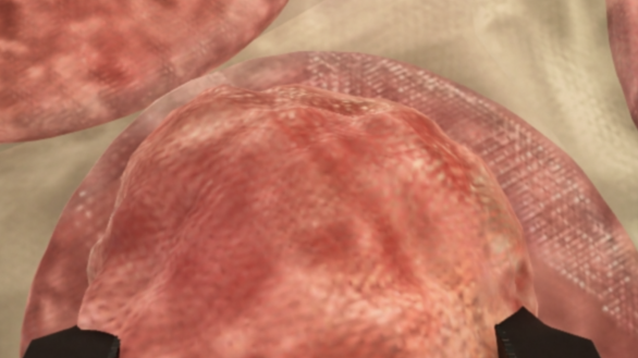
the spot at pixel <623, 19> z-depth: 21.4 cm
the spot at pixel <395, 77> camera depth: 20.3 cm
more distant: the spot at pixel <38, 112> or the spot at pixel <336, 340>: the spot at pixel <38, 112>
